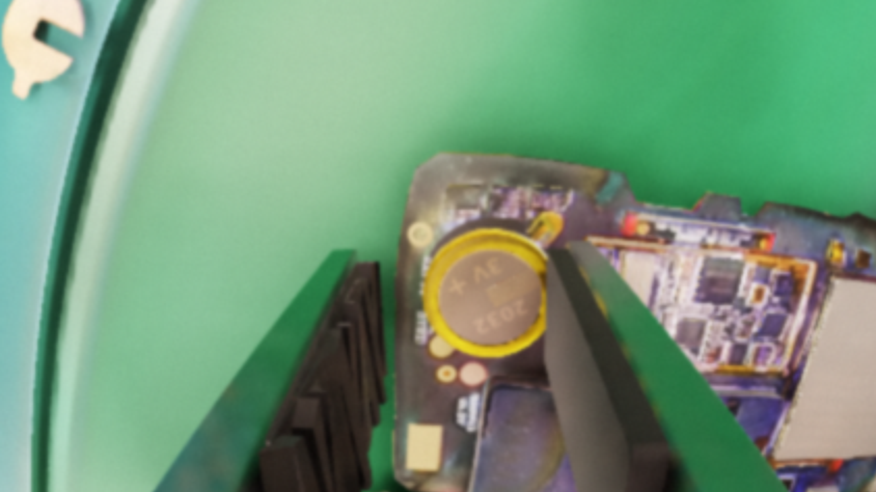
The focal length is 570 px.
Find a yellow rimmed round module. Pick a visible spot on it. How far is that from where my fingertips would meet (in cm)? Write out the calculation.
Where the fingertips would meet: at (463, 309), depth ~ 8.6 cm
Yellow rimmed round module: at (490, 272), depth ~ 8.7 cm
Ahead = object depth - fingertip depth = 8.7 - 8.6 = 0.1 cm
Right of the fingertips ~ 0.4 cm
Down from the fingertips ~ -0.6 cm
Straight-line distance = sqrt(ahead**2 + right**2 + down**2) = sqrt(0.1**2 + 0.4**2 + (-0.6)**2) = 0.7 cm
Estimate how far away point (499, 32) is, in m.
0.080
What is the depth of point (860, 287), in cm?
8.9
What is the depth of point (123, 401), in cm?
10.9
